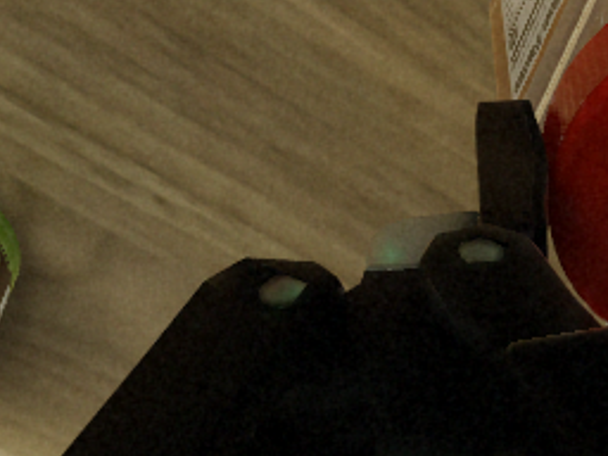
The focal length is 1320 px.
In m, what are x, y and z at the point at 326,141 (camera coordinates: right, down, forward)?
(0.005, -0.021, 0.315)

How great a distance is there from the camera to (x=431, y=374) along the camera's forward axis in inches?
4.79

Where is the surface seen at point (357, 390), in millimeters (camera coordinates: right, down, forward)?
(5, 15, 120)

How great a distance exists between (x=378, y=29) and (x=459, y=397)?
18.7 centimetres

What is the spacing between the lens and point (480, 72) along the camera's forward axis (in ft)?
0.994

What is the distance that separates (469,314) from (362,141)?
0.665ft

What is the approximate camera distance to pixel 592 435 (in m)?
0.091

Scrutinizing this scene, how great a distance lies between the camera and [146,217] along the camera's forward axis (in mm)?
329

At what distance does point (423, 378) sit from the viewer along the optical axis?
12.2 centimetres

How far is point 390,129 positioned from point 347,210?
24mm

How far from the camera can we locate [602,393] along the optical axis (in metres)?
0.096

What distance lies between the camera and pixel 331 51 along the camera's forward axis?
304 mm

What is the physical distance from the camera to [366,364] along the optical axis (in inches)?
4.70

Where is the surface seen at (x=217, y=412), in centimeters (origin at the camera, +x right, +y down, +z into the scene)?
(-0.7, 1.4, 10.4)

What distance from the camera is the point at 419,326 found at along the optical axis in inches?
4.86
